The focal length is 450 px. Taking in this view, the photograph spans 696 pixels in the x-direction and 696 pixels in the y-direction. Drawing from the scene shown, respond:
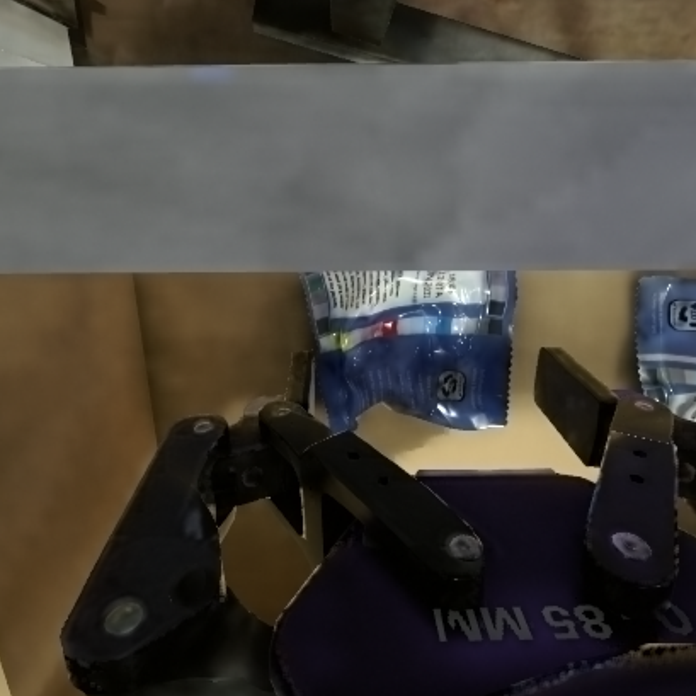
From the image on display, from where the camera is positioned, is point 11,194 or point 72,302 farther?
point 72,302

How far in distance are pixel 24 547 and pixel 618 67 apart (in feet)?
0.493

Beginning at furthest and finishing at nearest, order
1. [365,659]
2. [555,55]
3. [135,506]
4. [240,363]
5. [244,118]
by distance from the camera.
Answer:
[555,55] → [240,363] → [135,506] → [365,659] → [244,118]

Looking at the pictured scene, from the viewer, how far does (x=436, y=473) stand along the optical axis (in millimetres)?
98

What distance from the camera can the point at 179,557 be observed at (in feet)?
0.248

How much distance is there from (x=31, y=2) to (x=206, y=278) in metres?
0.708

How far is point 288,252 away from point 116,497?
0.505ft

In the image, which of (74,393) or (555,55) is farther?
(555,55)

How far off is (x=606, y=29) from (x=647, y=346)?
905 millimetres

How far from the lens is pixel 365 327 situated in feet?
0.526

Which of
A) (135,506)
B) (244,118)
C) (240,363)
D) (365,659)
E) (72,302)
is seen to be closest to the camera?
(244,118)

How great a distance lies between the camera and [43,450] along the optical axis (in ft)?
0.396

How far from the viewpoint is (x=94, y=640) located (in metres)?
0.063

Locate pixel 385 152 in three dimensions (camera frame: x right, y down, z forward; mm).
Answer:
(3, -18, 40)

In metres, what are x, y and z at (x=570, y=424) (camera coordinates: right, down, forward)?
(0.067, 0.022, 0.141)

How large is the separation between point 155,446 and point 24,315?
99 mm

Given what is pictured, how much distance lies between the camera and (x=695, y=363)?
169 mm

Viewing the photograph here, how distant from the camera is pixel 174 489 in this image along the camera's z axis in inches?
3.52

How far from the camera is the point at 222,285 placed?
0.169m

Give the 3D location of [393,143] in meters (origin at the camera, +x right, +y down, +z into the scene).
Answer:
(0.004, -0.019, 0.040)

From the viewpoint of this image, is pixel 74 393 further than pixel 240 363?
No

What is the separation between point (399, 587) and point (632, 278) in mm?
154

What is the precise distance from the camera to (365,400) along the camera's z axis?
163 mm
